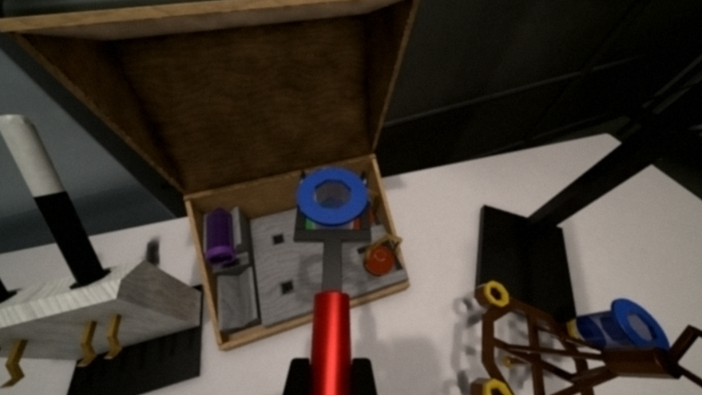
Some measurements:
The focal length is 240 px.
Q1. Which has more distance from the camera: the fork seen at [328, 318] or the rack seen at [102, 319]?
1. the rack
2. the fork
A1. 1.

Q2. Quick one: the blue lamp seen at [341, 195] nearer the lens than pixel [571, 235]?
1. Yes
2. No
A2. 1.

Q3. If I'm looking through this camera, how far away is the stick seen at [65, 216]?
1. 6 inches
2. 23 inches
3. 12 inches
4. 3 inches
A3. 1.

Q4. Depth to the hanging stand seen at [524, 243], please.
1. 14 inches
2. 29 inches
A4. 1.

